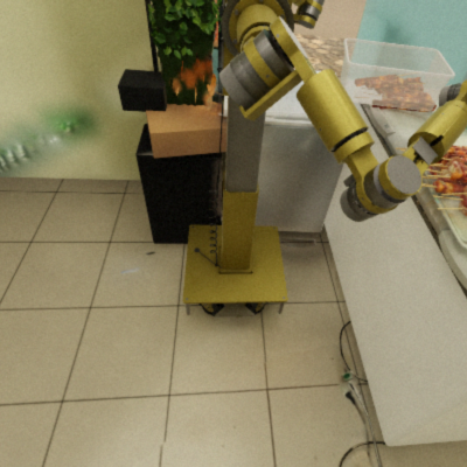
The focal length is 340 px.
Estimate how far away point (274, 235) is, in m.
1.94
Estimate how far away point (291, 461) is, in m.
1.43
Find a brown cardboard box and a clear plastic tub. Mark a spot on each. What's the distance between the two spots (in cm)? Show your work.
Brown cardboard box: pixel (189, 120), depth ≈ 156.9 cm
Clear plastic tub: pixel (388, 62), depth ≈ 168.8 cm
Difference in the image plane ≈ 100.8 cm
Depth difference = 168.8 - 156.9 = 11.9 cm
Straight-line distance = √(difference in the image plane² + depth difference²) = √(100.8² + 11.9²) = 101.5 cm
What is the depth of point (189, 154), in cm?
160.6
